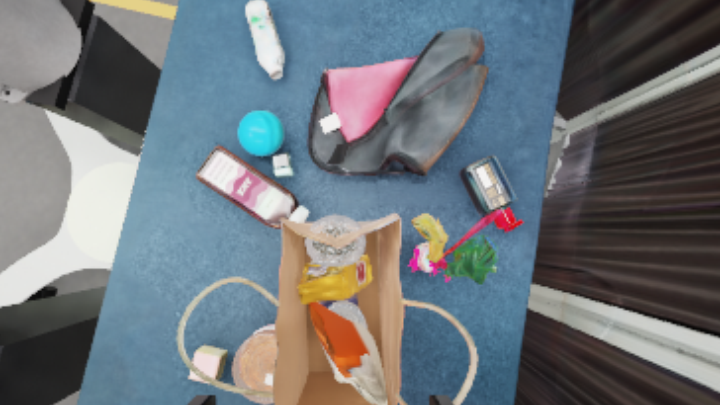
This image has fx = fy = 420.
- How much distance separates the camera from the blue ball at <268, 133>? Measure in cm. Roughly is fine. Answer in a sentence.
- That's 54 centimeters.
- When you look at this picture and think about how far things are from the camera, which would you say is nearer, the dark brown bottle at <244, 178> or the colourful decoration at <477, 251>? Tell me briefly.
- the colourful decoration
- What's the z-distance of the spot at <212, 143> from the camera? Measure in cm. Roughly is fine. Tell me briefly.
- Somewhere near 60 centimeters.
- Could you work out the distance between the blue ball at <268, 133> and the black bottle at <485, 200>? Measure in cm. Roughly is fine. Tell me briefly.
- Close to 31 centimeters.
- So how far away from us is the spot at <173, 226> in this picture? Measure in cm. Roughly is fine. Tell me briefly.
- Somewhere near 59 centimeters.
- I'd like the distance from the camera to the white container at <262, 10>. Measure in cm. Roughly is fine. Tell me briefly.
- 59 centimeters, roughly.
- Let me know the depth of the black bottle at <485, 200>. Measure in cm. Roughly is fine. Answer in a sentence.
- I'd say 57 centimeters.
